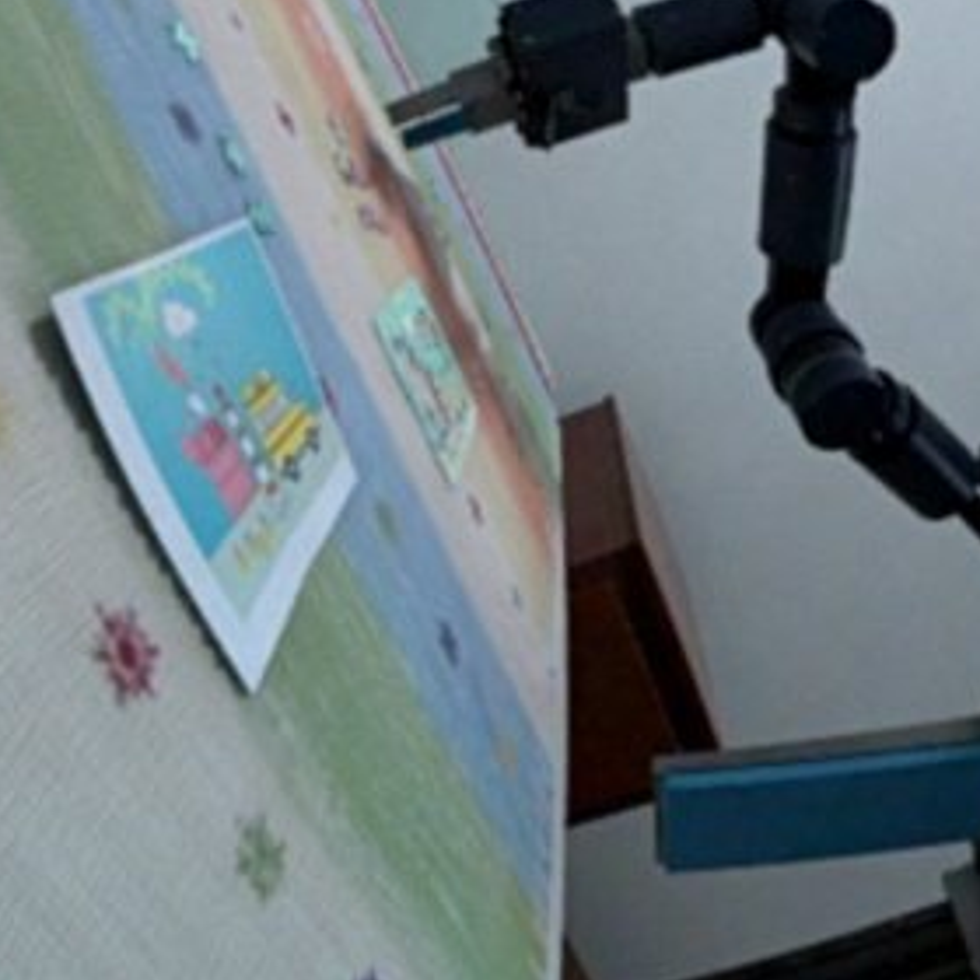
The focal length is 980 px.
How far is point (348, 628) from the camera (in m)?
0.32
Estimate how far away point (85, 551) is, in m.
0.20
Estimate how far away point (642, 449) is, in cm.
200.6
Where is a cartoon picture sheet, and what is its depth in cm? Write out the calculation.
Location: (222, 491)
Edge pixels: (150, 259), (293, 604)
Apparent size = √((293 − 150)² + (604 − 259)²) = 373 px
Physical size ≈ 11.1 cm
Depth = focal length × physical size / apparent size = 980 × 11.1 / 373 = 29.2 cm
